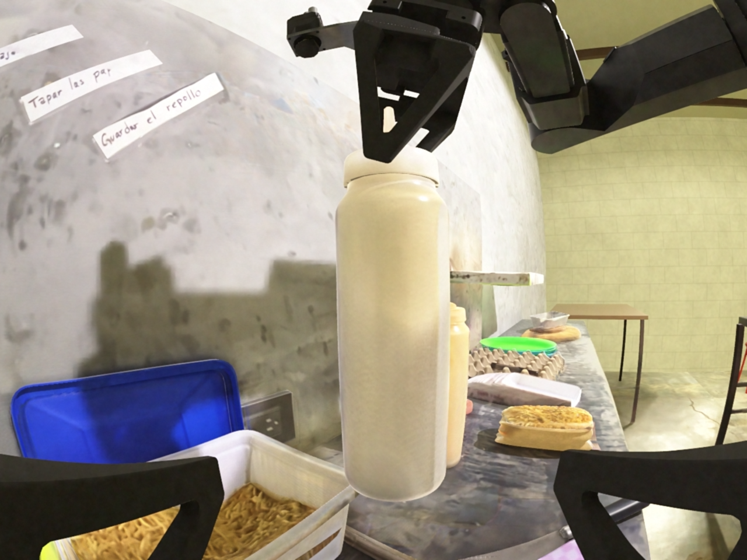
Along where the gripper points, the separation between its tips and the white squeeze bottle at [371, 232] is 0.09 m.
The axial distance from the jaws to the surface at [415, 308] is 0.09 m.
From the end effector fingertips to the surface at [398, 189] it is 0.13 m.
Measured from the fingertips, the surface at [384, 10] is 0.22 m away.
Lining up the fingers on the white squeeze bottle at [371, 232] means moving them 0.01 m to the left and 0.08 m up.
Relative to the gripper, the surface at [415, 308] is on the right.
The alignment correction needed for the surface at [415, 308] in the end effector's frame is 0.02 m to the right and 0.04 m up.
